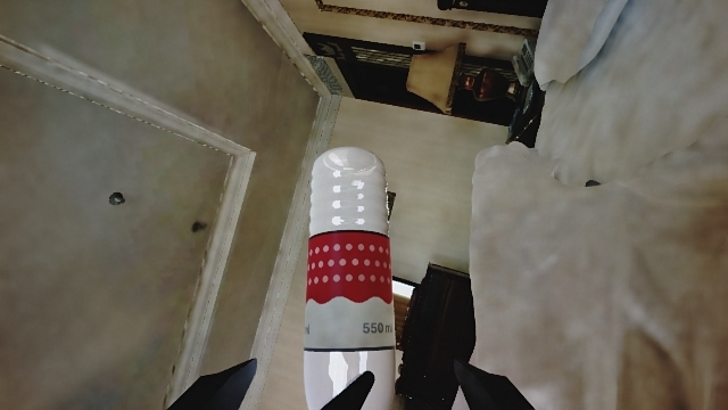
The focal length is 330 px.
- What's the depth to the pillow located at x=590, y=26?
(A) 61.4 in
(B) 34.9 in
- (B)
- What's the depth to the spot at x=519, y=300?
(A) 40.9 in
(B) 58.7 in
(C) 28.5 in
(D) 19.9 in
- (D)
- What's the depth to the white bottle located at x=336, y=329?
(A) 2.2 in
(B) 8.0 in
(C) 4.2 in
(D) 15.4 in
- (B)
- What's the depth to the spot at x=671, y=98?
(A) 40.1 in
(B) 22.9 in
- (B)
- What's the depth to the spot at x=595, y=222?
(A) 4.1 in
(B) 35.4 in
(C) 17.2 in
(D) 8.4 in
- (C)
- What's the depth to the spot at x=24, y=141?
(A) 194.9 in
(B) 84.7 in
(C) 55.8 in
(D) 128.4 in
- (C)
